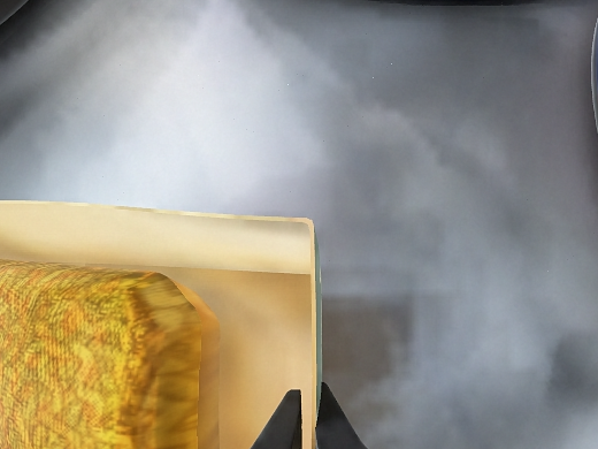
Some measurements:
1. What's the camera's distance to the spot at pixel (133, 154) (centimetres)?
24.2 centimetres
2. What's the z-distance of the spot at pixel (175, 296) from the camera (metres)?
0.120 metres
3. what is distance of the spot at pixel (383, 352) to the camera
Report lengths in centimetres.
19.5 centimetres
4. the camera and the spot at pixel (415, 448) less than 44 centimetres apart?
yep
